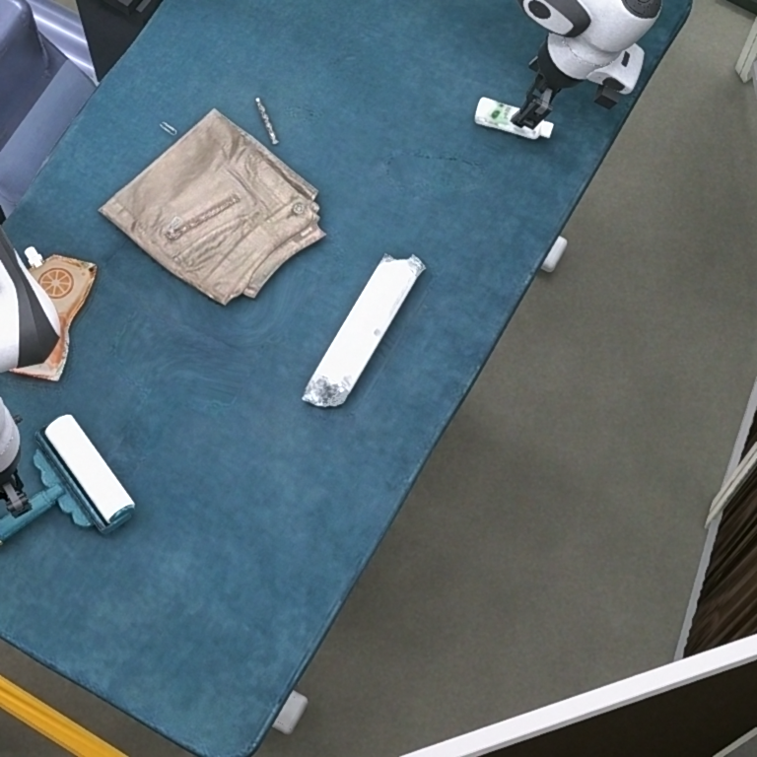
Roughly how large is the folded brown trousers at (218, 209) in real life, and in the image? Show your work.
True size ~ 24.3 cm
Edges: (158, 157), (281, 264)
Apparent size = sqrt((281 - 158)**2 + (264 - 157)**2) = 163 px
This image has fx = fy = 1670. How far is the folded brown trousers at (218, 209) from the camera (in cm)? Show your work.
Distance from the camera = focal length * true size / apparent size = 1670 * 24.3 / 163 = 249.0 cm
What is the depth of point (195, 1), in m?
2.533
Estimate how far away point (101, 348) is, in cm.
233.0
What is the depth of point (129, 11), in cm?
251.4
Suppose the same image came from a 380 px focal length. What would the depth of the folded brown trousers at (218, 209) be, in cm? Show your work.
Distance from the camera = focal length * true size / apparent size = 380 * 24.3 / 163 = 56.7 cm
